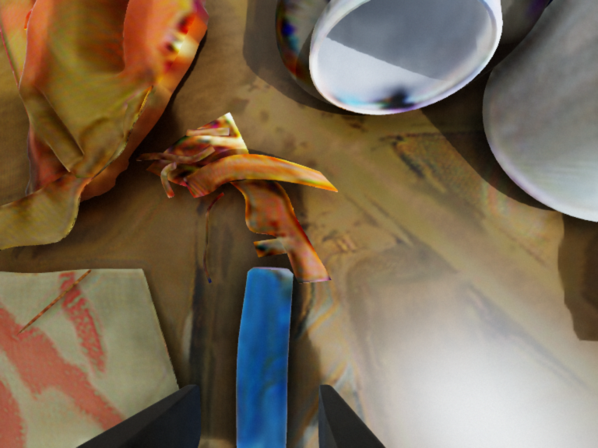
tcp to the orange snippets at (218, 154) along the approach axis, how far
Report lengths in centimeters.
Around 2.7 cm forward.
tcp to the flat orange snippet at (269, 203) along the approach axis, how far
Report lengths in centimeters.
Around 2.0 cm forward.
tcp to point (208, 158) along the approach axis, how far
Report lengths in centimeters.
Around 2.7 cm forward.
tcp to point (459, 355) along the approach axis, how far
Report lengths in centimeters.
Around 0.7 cm forward.
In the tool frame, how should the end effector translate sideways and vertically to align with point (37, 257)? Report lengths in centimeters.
The alignment correction needed for point (37, 257) in the gripper's own frame is 7.9 cm left and 3.2 cm up.
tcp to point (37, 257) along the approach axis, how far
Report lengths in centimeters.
Around 2.8 cm forward.
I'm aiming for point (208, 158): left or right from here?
Left, as far as I can tell.
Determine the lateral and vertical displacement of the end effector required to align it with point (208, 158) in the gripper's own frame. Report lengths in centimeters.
It's 2.0 cm left and 6.5 cm up in the gripper's frame.
